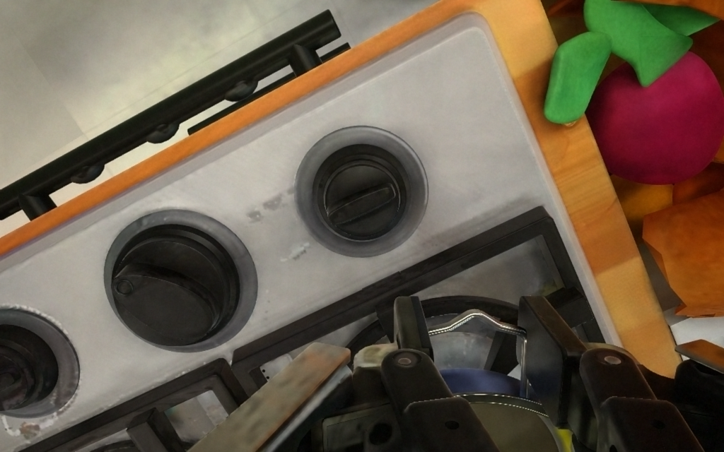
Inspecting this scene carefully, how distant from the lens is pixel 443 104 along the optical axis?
0.648 feet

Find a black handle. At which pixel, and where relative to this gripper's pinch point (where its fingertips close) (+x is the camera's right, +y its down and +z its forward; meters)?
[76,171], offset (-0.179, -0.057, 0.110)

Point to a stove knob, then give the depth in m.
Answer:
(355, 181), 0.189 m

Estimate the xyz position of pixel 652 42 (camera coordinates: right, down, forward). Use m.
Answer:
(0.108, -0.068, 0.203)

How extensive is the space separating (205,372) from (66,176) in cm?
13.7

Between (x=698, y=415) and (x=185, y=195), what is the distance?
17.3cm

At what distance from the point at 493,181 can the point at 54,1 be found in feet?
2.484

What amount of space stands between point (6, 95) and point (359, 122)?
770 mm

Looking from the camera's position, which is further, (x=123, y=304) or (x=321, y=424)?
(x=123, y=304)

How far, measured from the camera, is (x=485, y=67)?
0.194 meters

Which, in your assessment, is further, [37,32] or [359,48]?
[37,32]

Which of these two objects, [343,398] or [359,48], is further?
[359,48]

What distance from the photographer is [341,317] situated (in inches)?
8.22

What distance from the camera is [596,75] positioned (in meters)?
0.207

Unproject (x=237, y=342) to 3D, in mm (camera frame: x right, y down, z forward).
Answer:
(-51, 48, 224)

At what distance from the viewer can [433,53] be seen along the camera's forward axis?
0.632ft

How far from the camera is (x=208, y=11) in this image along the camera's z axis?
29.03 inches

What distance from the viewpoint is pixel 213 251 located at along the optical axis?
0.205 metres

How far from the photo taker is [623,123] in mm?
221
